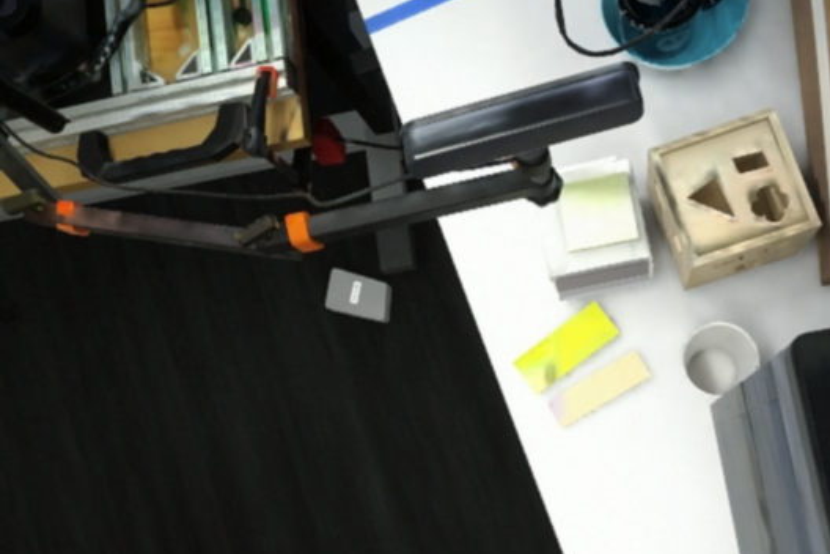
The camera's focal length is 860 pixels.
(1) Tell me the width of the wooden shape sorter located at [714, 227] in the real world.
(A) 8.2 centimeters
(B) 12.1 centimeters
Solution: (B)
